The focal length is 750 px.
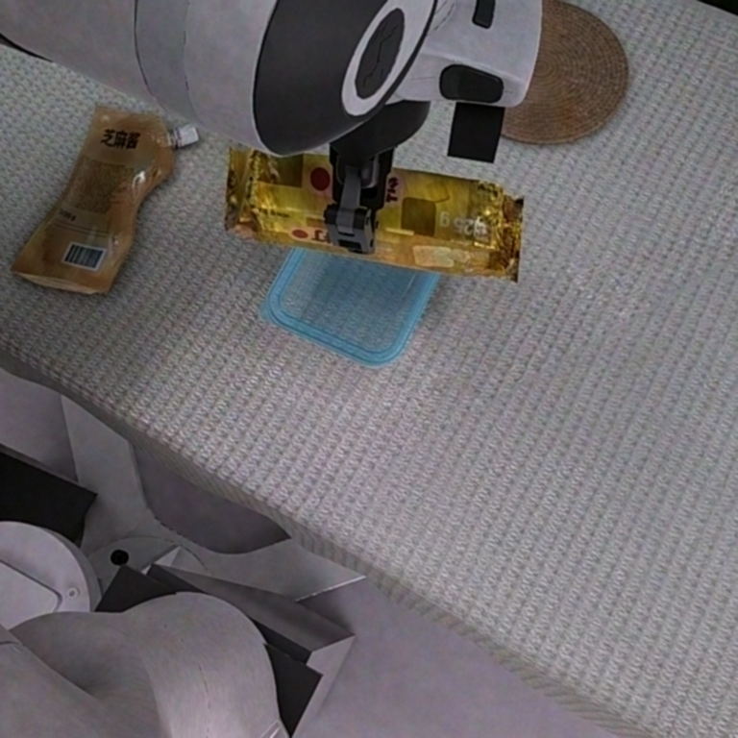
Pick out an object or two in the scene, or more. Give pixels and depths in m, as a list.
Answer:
- brown spouted pouch [73,231]: 0.640 m

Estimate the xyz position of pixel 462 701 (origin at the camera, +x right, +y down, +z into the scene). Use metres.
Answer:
(0.149, 0.529, 1.198)

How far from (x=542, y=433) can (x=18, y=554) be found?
22.24 inches

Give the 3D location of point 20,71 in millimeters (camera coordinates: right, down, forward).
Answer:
(-336, -286, 726)

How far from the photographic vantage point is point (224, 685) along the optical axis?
1.462 feet

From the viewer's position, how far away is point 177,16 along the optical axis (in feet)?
0.780

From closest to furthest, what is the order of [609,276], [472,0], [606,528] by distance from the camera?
[472,0], [606,528], [609,276]

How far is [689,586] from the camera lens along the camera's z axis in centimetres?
55.9

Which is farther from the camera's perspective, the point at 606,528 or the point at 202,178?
the point at 202,178

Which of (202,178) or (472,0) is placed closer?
(472,0)

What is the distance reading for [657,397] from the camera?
1.987 ft

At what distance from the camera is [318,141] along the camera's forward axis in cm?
27.8

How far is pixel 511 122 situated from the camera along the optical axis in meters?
0.684

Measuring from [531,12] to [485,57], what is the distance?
42 millimetres

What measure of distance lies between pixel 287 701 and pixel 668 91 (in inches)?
24.27

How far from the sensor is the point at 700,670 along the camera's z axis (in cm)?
54.1

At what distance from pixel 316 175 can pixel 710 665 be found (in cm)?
45.0

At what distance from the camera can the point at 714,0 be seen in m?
0.954
